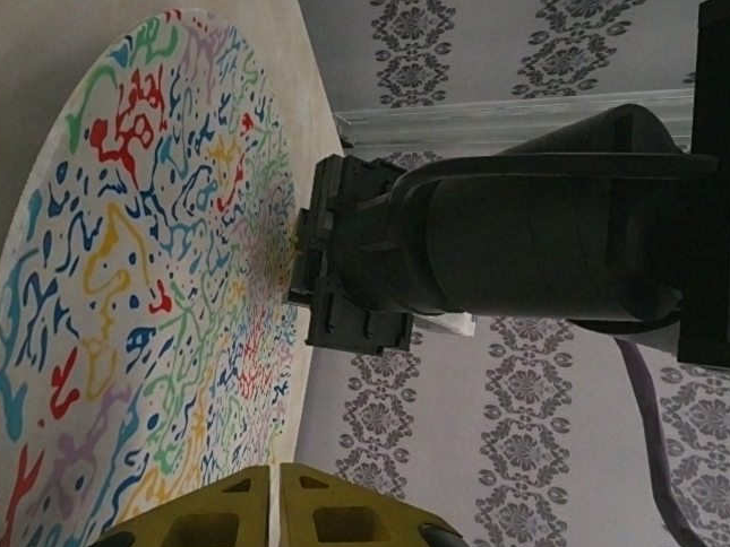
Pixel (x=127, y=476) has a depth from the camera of 9.1 centimeters.
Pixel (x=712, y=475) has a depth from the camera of 36.9 centimeters.
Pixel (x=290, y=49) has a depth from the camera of 25.5 centimeters.
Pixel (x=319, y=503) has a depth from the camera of 6.3 centimeters.
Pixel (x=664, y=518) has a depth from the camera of 16.8 centimeters.
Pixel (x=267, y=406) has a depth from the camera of 24.6 centimeters.
